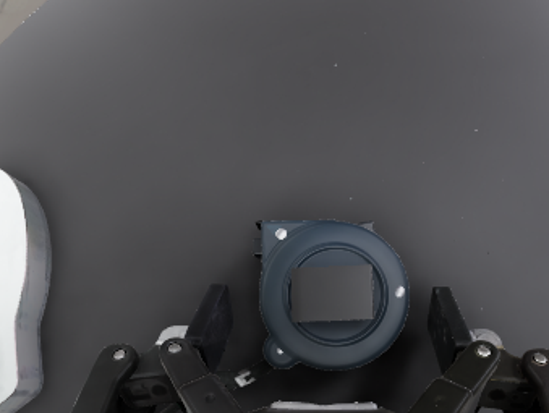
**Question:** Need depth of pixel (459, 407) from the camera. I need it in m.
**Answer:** 0.079 m

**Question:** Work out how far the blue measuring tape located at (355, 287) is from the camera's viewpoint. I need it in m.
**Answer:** 0.137 m

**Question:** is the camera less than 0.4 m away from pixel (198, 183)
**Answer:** Yes

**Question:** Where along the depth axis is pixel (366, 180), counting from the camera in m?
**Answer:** 0.193 m

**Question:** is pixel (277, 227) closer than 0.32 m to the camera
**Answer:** Yes

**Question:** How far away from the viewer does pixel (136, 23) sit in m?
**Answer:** 0.275 m

